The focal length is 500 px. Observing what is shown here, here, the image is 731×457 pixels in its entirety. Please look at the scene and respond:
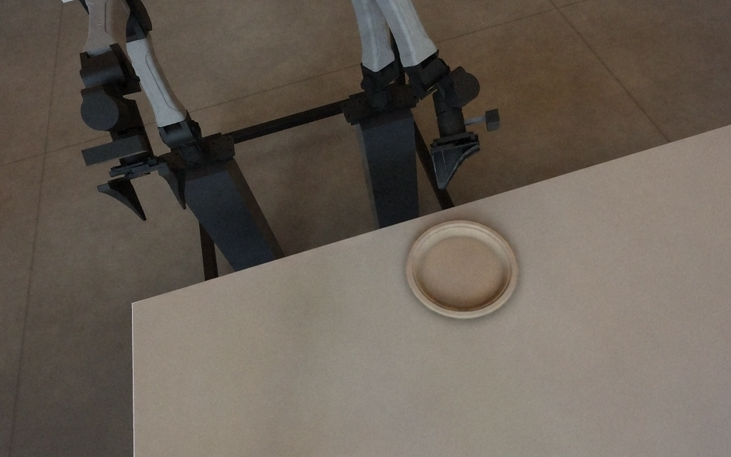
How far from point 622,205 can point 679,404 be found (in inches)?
16.44

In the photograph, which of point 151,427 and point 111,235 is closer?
point 151,427

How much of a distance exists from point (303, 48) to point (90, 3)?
1.852 metres

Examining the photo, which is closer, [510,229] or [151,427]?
[151,427]

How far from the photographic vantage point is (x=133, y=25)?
1.024 metres

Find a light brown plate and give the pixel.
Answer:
(485, 277)

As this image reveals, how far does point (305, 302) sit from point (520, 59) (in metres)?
1.914

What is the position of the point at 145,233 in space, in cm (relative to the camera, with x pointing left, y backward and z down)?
(93.8, -215.7, 2.0)

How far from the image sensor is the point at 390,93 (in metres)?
1.344

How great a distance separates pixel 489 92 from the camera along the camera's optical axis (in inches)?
92.85

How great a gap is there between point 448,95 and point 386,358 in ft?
1.760

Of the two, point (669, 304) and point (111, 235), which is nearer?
point (669, 304)

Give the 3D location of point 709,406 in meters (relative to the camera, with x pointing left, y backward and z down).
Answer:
(-0.586, -0.860, 0.303)

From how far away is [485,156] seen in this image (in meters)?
2.158

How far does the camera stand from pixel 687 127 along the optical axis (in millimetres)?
2112

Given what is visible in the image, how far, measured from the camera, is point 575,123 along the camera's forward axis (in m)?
2.195

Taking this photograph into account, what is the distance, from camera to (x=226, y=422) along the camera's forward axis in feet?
3.096

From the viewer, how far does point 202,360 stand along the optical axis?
1015 millimetres
